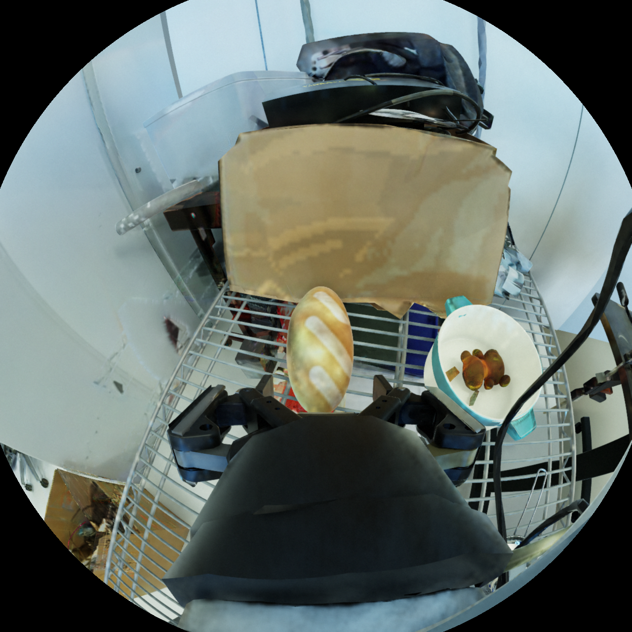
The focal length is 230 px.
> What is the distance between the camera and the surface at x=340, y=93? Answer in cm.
approximately 19 cm
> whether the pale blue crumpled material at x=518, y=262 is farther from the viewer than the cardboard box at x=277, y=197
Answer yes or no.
yes
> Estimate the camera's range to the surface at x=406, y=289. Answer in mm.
approximately 272 mm
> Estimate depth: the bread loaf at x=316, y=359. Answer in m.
approximately 0.19 m
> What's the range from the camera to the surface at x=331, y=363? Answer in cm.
approximately 19 cm
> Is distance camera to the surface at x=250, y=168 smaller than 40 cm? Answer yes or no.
yes
